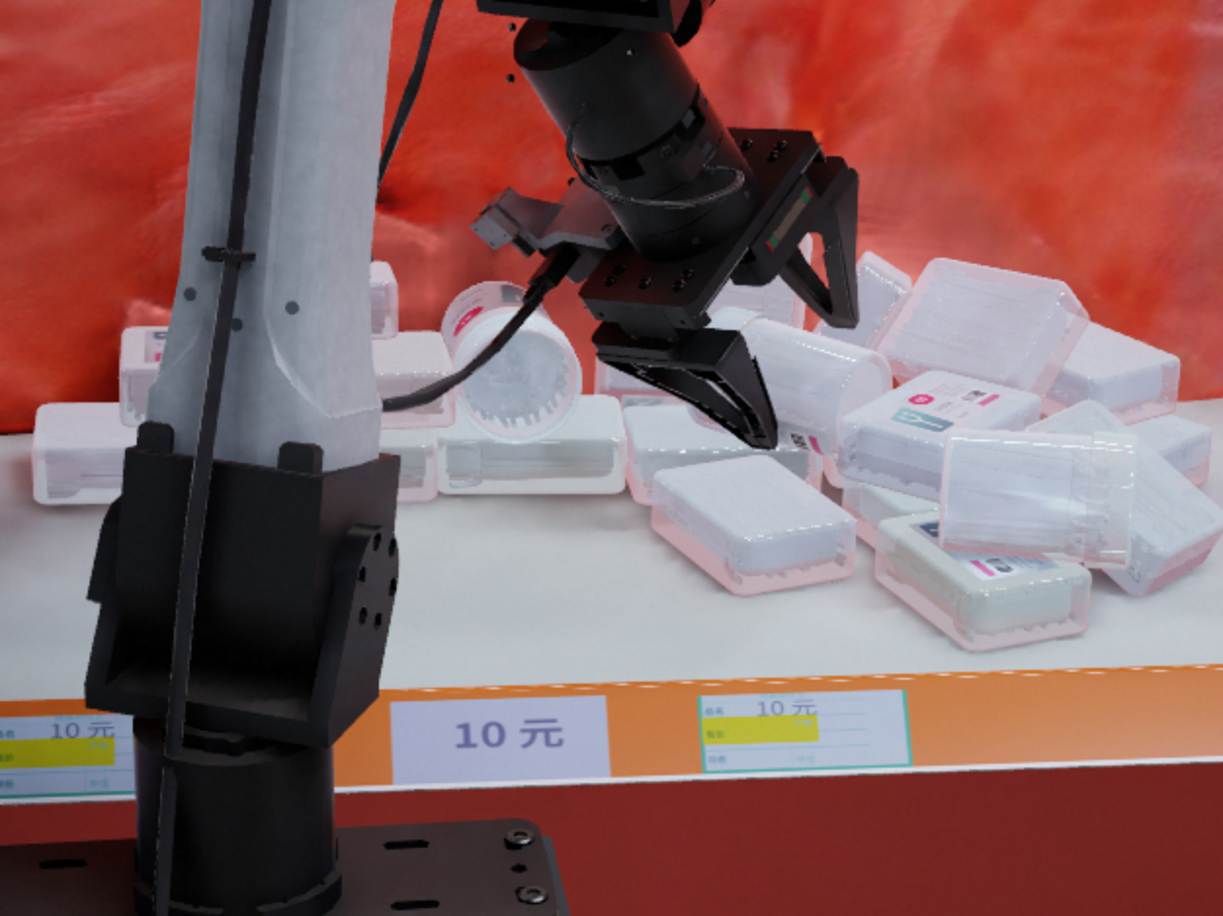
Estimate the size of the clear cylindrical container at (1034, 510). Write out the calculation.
Physical size ≈ 5.7 cm
Edge pixels: (942, 488), (1088, 499)
Apparent size = √((1088 - 942)² + (499 - 488)²) = 146 px
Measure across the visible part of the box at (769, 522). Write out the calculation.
Physical size ≈ 7.8 cm
Edge pixels: (664, 539), (845, 510)
Apparent size = √((845 - 664)² + (539 - 510)²) = 183 px
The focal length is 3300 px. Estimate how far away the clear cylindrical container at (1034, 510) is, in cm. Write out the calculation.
Distance = focal length × physical size / apparent size = 3300 × 5.7 / 146 = 128.8 cm
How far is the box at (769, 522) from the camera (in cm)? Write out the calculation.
Distance = focal length × physical size / apparent size = 3300 × 7.8 / 183 = 140.7 cm
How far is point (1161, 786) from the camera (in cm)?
160.5
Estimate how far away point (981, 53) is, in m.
1.45
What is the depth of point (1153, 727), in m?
1.23
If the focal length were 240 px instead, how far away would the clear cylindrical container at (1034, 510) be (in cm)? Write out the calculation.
Distance = focal length × physical size / apparent size = 240 × 5.7 / 146 = 9.4 cm
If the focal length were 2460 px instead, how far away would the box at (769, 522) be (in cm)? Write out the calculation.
Distance = focal length × physical size / apparent size = 2460 × 7.8 / 183 = 104.9 cm
